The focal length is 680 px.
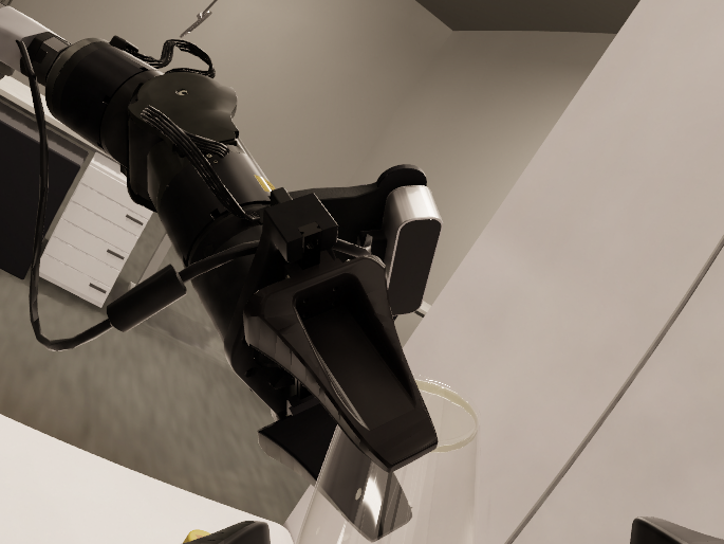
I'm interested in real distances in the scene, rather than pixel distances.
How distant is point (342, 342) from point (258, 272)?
40mm

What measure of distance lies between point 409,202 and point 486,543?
1.666ft

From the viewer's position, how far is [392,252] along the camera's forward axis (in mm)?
325

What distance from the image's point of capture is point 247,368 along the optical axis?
0.288 m

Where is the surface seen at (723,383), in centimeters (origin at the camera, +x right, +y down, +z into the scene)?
(32.3, 9.7, 54.8)

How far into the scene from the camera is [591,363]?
695mm

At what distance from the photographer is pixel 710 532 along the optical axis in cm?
48.5

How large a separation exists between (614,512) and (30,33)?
2.019ft

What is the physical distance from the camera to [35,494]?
75.0cm

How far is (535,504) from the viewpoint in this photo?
2.171 ft

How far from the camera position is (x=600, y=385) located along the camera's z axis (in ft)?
2.193

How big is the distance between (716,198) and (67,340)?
635 millimetres

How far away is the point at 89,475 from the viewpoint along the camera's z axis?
860 mm

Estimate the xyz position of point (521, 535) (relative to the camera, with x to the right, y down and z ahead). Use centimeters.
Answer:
(16.3, 27.2, 66.0)

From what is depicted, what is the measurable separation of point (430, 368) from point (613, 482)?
37.6 centimetres

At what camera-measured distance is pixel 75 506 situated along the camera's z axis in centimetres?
78.0

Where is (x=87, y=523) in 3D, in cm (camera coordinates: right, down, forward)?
(-34.8, 30.0, 76.4)

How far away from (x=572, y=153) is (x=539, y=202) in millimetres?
84
